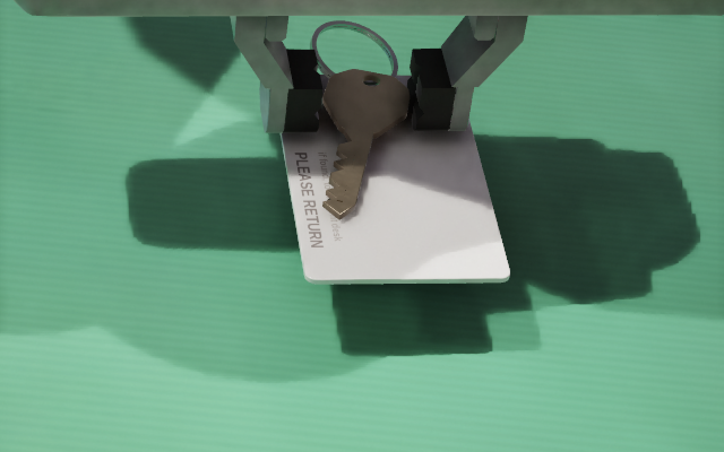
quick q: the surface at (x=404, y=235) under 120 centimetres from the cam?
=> Yes
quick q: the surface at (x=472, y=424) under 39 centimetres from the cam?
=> No
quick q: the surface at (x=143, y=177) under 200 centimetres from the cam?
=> Yes
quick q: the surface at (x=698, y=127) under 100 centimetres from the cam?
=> Yes
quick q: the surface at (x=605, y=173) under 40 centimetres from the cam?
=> No
